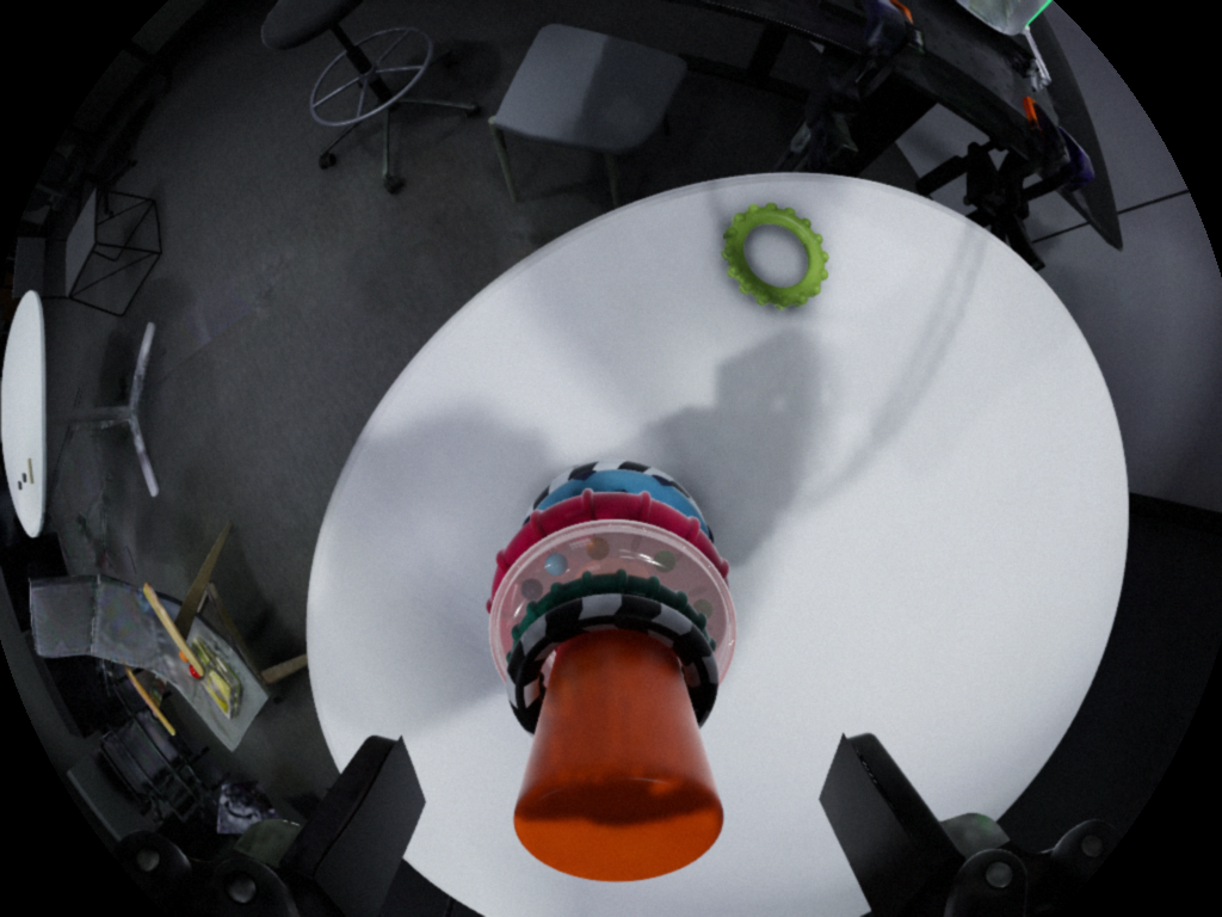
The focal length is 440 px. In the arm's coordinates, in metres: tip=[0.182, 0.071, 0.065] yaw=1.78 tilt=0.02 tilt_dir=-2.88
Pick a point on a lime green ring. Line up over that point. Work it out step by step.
Lime green ring: at (759, 214)
Going straight down, the gripper lands at: (614, 547)
Error right in the picture ≈ 0.085 m
Error up in the picture ≈ 0.190 m
Picture right, in the arm's axes = (cos(yaw), sin(yaw)) = (cos(1.78), sin(1.78)) = (-0.208, 0.978)
Picture up, in the arm's axes = (-sin(yaw), cos(yaw)) = (-0.978, -0.208)
Move = error right · picture right + error up · picture up = 0.085 · (-0.208, 0.978) + 0.190 · (-0.978, -0.208) = (-0.203, 0.044) m
Target = tip + move = (0.182, 0.071) + (-0.203, 0.044) = (-0.021, 0.115) m
Length of the move = √((-0.203)² + 0.044²) = 0.208 m
Lined up before the move (within 0.02 m)? 0.208 ≥ 0.02, so no
